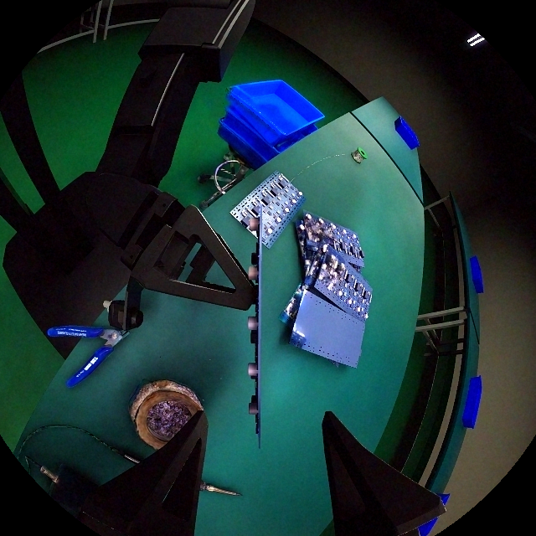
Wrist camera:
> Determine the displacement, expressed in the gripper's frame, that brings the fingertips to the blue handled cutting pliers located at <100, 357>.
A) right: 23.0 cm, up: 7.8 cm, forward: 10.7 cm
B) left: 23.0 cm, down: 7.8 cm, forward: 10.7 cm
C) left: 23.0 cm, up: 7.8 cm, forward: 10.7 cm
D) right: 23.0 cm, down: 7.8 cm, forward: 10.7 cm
B) left: 23.0 cm, down: 7.8 cm, forward: 10.7 cm
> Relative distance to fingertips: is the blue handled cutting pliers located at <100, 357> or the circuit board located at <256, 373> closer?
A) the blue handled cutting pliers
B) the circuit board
B) the circuit board
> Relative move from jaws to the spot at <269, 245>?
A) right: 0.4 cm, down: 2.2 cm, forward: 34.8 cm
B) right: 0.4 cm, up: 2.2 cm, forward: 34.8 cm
B) right: 0.4 cm, up: 2.2 cm, forward: 34.8 cm
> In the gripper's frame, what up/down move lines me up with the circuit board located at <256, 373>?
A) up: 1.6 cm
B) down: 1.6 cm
B) down: 1.6 cm
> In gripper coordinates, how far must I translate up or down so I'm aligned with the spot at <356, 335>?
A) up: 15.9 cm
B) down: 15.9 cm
B) down: 15.9 cm
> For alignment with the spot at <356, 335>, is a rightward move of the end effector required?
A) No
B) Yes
B) Yes
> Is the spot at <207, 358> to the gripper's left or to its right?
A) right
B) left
B) left
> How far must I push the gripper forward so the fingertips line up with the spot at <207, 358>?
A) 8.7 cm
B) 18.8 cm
B) 18.8 cm
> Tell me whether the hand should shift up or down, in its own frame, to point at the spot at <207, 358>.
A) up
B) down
B) down
